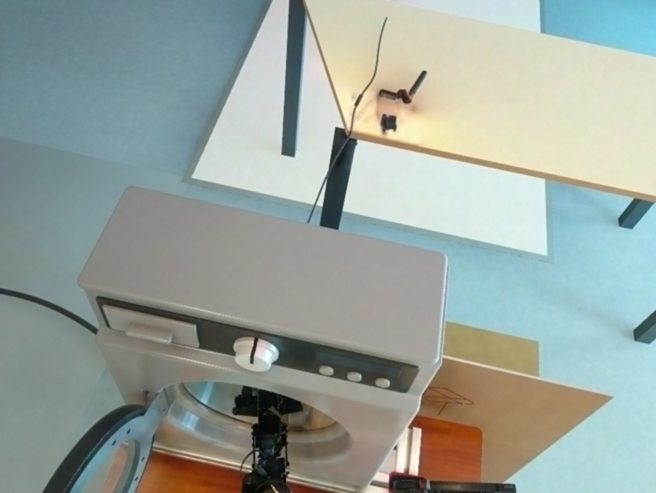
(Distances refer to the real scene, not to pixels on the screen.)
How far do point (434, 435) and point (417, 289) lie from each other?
19.90 inches

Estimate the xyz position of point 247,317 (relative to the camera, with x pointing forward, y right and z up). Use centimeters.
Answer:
(61.2, -8.3, -7.3)

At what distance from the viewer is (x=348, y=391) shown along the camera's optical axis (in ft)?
2.234

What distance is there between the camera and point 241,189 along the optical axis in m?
2.296

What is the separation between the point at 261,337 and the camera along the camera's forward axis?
63.2 centimetres

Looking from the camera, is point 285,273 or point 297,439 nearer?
point 285,273

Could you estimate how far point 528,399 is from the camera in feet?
3.378

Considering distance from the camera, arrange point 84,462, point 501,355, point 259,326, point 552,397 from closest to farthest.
point 259,326 < point 84,462 < point 552,397 < point 501,355

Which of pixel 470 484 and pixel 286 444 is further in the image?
pixel 470 484

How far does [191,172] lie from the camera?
91.47 inches

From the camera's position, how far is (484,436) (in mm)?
1199

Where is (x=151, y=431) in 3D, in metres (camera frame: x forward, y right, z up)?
(0.824, -0.243, -0.255)

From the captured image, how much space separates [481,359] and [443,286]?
0.726 metres

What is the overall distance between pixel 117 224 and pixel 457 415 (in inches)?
30.16

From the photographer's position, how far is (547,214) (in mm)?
2381

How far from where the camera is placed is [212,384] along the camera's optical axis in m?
0.926

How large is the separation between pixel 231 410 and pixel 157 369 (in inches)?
9.76
